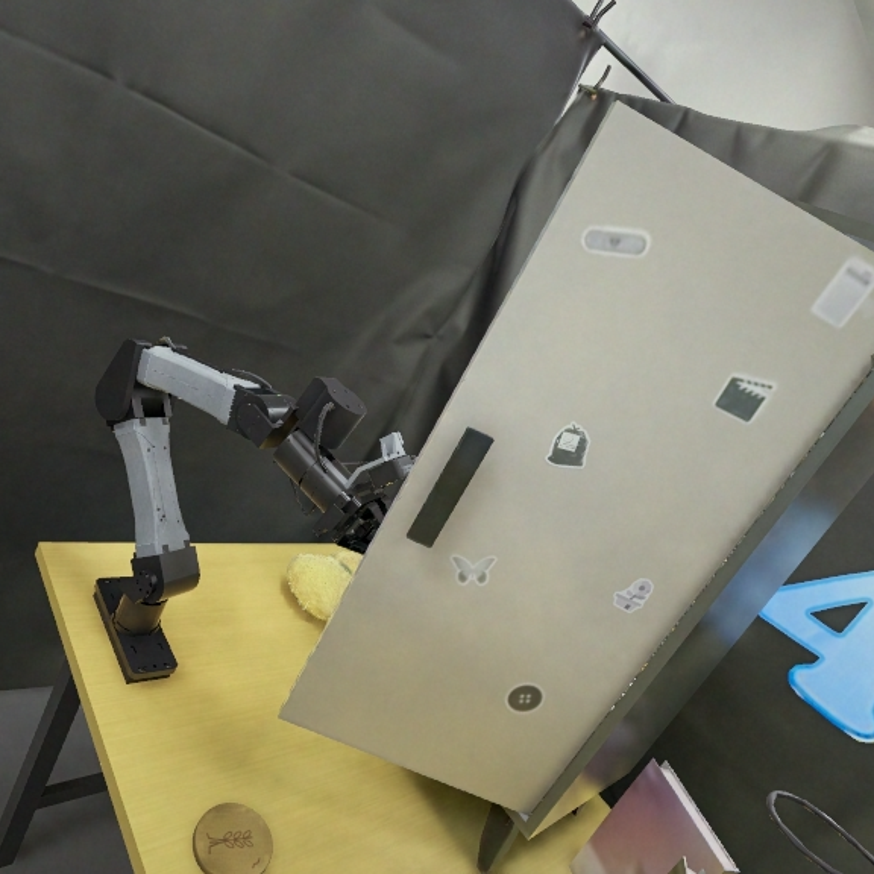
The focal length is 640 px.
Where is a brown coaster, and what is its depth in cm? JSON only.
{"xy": [217, 838], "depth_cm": 76.3}
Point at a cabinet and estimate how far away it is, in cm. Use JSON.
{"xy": [656, 336], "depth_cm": 63.9}
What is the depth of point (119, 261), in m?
1.311
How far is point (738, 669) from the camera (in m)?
1.215
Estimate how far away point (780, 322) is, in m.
0.634
